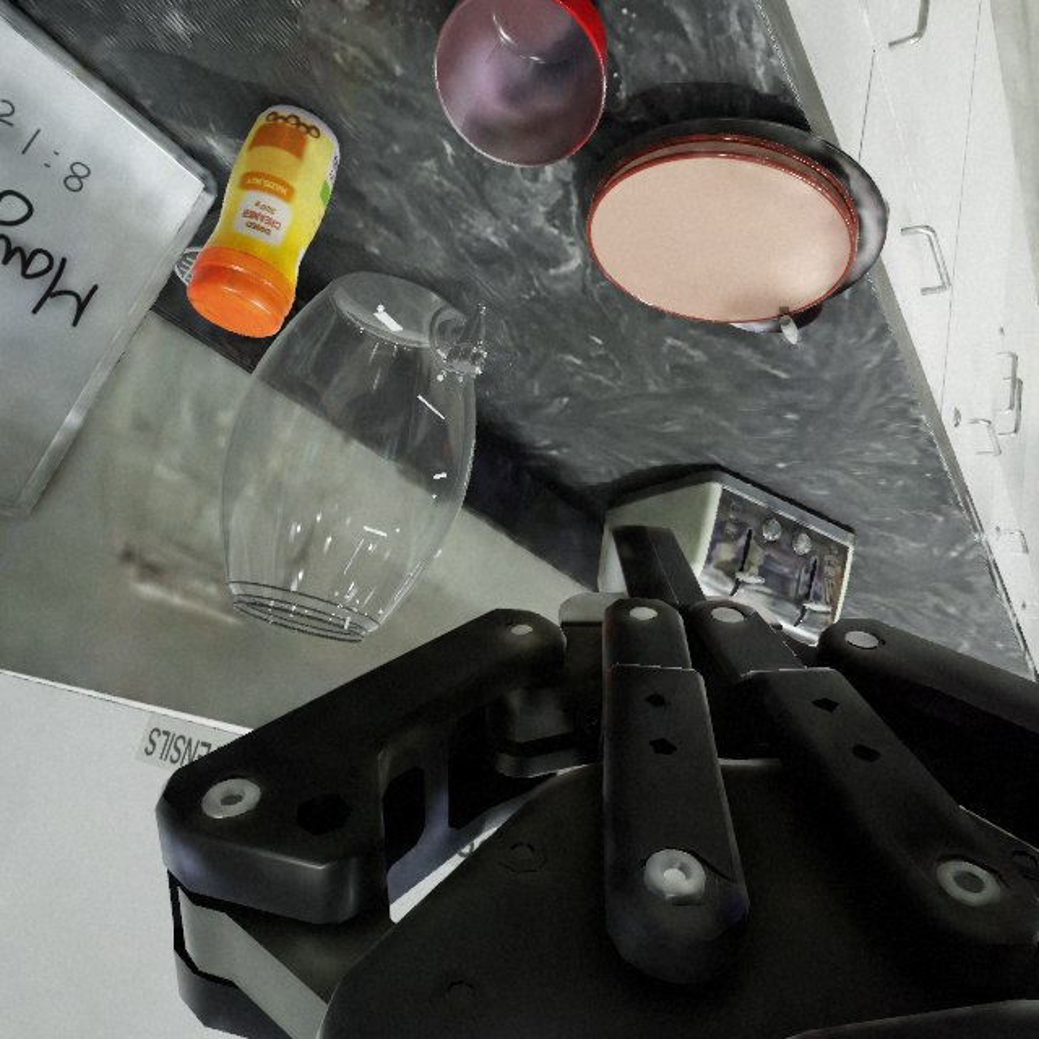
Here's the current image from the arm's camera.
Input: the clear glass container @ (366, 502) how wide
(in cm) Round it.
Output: 23
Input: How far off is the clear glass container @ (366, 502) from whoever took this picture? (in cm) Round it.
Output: 76
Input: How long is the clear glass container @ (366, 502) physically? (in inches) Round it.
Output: 15
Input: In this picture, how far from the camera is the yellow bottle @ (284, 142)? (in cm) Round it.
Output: 65
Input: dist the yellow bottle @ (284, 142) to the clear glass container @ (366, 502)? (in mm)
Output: 298
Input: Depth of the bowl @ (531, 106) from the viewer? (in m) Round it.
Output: 0.57
